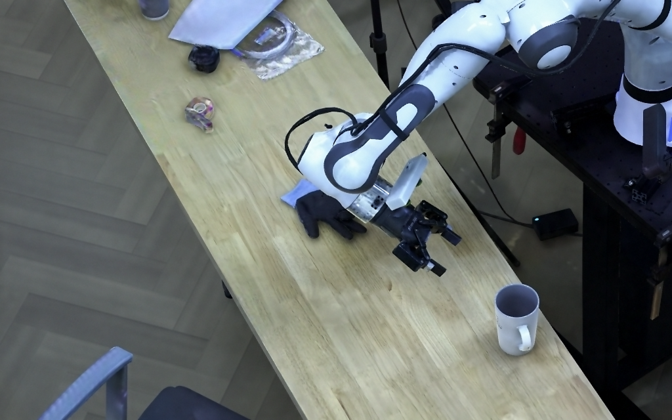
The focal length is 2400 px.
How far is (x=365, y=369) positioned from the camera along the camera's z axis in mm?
4606

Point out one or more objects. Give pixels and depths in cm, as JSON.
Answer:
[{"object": "white mug", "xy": [517, 320], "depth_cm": 451.0}, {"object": "small black gadget", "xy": [203, 61], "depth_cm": 512.8}, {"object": "clear plastic bag", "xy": [269, 37], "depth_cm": 518.8}, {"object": "office chair", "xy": [113, 359], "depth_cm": 470.9}, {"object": "power brick", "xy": [569, 222], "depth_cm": 566.8}]

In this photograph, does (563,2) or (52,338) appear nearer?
(563,2)

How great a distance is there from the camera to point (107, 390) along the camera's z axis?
188.79 inches

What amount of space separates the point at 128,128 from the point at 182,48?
0.823 meters

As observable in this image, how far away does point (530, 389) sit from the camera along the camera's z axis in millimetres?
4553

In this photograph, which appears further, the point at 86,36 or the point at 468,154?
the point at 468,154

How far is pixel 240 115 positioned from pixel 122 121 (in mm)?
1004

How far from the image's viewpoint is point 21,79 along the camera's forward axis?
20.089 ft

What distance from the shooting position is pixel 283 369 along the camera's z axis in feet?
15.146

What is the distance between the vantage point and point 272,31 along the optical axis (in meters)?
5.201

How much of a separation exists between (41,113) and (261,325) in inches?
60.96

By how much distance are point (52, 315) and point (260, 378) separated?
53.2 cm

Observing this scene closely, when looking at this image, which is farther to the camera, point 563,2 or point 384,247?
point 384,247

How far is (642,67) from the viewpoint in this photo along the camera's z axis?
453.7 cm

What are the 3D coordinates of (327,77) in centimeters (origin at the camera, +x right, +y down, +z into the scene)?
(-1.9, -28.3, 512.2)

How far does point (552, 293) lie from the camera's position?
5570mm

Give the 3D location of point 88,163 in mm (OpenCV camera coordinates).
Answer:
(-610, -116, 5921)
